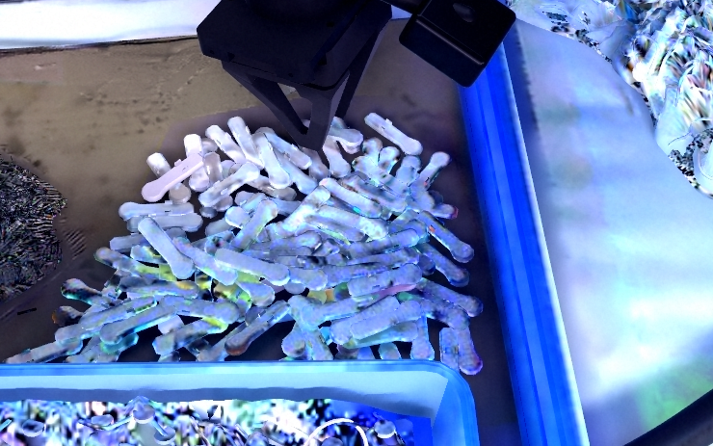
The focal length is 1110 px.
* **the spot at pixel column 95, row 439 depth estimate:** 46.1 cm
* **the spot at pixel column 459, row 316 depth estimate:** 58.0 cm
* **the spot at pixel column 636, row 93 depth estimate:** 67.5 cm
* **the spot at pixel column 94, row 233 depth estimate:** 59.9 cm
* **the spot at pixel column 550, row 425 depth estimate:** 46.0 cm
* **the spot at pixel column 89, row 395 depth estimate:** 47.7 cm
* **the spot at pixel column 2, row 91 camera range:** 65.0 cm
